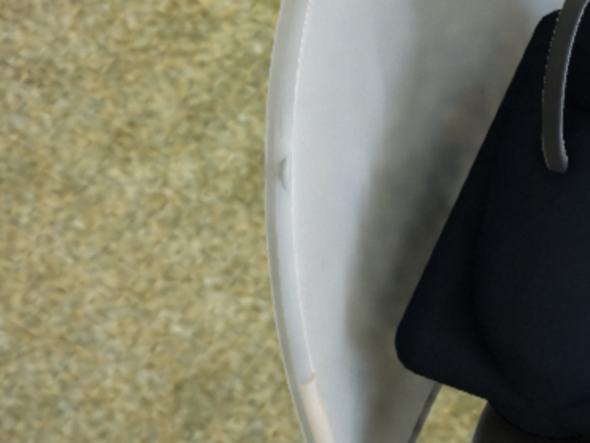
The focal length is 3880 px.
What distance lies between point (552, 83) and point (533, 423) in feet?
0.728

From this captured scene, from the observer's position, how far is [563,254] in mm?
2344

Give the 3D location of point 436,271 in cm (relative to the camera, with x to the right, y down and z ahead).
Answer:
(8.7, 3.1, 240.0)

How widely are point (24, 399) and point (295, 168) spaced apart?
3.134 ft

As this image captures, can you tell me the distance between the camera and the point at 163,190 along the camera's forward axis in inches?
128.83

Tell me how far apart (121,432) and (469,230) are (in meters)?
0.800

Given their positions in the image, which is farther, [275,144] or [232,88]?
[232,88]

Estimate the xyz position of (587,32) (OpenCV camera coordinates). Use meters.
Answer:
(0.176, -0.114, 2.332)

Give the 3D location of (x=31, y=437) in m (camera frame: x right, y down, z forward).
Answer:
(-0.214, 0.175, 3.153)

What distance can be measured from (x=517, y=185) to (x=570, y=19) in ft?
0.420

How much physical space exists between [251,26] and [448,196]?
2.735 ft

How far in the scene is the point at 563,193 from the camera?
7.719 feet

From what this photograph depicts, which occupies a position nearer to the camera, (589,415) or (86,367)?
(589,415)

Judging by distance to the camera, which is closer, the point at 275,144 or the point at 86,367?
the point at 275,144

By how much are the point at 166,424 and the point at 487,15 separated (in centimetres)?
76.0

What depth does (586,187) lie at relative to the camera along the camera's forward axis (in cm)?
235.0

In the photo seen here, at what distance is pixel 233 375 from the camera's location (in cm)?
318.2

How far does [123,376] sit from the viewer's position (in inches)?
125.23

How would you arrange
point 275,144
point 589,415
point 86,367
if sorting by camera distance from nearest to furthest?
point 275,144, point 589,415, point 86,367

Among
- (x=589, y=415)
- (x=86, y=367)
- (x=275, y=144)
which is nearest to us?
(x=275, y=144)

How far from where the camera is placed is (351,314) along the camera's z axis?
2.413m

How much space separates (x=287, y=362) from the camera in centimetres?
230.0

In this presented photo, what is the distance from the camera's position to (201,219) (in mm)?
3258
